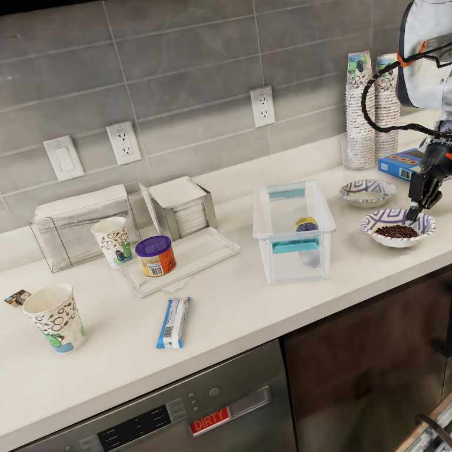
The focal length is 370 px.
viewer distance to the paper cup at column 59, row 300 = 72.5 cm
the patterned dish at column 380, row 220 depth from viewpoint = 87.1 cm
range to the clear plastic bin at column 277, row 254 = 73.9 cm
